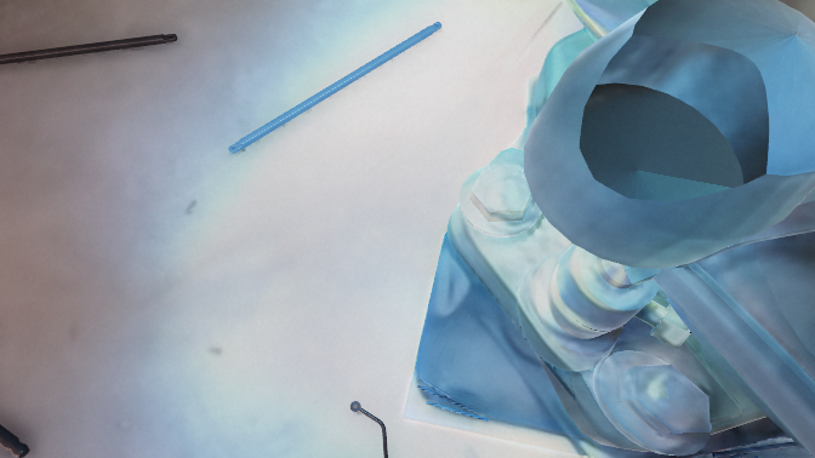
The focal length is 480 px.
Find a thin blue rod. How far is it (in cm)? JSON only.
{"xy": [268, 127], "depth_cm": 17.6}
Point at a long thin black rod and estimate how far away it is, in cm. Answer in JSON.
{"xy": [9, 444], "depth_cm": 13.8}
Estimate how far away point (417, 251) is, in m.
0.163
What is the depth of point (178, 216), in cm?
16.7
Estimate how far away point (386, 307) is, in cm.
15.6
